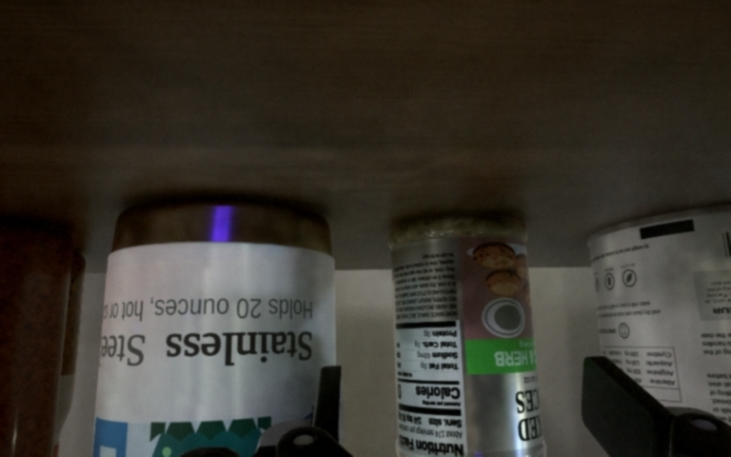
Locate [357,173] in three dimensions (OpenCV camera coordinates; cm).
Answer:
(-0.2, -1.5, 13.9)

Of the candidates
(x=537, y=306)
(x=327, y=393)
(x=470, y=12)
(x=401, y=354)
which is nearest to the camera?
(x=470, y=12)

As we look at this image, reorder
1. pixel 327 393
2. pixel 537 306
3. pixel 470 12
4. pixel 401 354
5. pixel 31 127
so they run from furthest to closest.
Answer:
pixel 537 306 > pixel 401 354 > pixel 327 393 > pixel 31 127 > pixel 470 12

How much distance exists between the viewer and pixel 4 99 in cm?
9.3

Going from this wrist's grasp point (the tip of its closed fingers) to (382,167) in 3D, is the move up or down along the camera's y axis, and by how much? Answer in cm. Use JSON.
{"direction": "up", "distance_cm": 6.4}

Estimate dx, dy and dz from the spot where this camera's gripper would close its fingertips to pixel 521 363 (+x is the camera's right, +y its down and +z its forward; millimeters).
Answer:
(25, -1, 15)

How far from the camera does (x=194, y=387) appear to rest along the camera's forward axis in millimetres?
139

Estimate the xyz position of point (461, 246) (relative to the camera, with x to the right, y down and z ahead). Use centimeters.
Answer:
(3.4, 0.6, 18.3)

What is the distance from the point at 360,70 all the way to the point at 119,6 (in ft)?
0.119

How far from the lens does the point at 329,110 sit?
0.101 meters

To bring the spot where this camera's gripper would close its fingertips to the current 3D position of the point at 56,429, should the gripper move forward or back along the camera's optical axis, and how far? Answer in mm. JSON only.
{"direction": "forward", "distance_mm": 62}

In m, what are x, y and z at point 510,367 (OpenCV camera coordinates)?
(0.050, 0.048, 0.176)

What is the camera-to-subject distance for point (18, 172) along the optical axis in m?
0.132

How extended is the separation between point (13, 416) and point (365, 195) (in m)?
0.136

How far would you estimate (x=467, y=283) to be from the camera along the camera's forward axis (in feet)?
0.591

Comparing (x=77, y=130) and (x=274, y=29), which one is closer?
(x=274, y=29)

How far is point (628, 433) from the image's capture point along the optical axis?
0.425 ft

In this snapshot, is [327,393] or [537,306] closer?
[327,393]

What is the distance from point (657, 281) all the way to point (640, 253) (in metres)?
0.012

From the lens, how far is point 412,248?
0.191 metres

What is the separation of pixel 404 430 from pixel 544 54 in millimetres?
145

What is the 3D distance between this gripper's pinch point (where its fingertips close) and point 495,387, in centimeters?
1.8

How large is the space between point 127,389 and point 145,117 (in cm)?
8.2

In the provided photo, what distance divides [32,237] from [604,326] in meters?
0.226

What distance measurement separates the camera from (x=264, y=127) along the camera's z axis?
0.352ft

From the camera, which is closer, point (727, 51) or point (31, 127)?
point (727, 51)

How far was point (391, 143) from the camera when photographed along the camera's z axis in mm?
118
